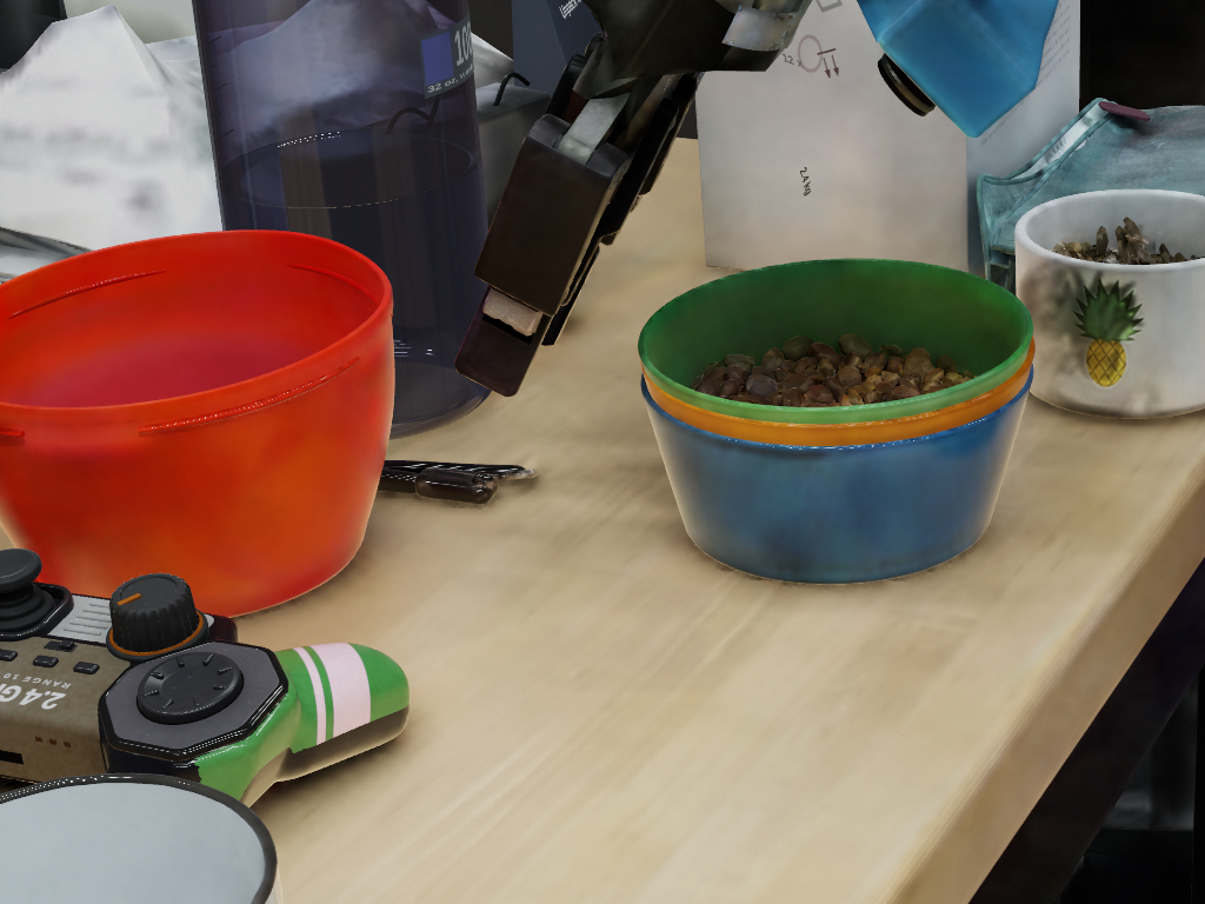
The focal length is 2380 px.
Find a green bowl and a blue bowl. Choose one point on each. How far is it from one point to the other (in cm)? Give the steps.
Green bowl: pixel (938, 312), depth ~ 76.1 cm
Blue bowl: pixel (750, 504), depth ~ 69.2 cm
Offset across the image ~ 8.8 cm
Depth offset = 76.1 - 69.2 = 6.9 cm
Total distance = sqrt(offset across the image**2 + depth offset**2) = sqrt(8.8**2 + 6.9**2) = 11.2 cm
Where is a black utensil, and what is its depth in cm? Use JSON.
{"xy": [431, 482], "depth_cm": 77.4}
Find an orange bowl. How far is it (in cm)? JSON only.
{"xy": [783, 430], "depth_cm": 67.2}
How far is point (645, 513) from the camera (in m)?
0.76
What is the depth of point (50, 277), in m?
0.76
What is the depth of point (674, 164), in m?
1.09
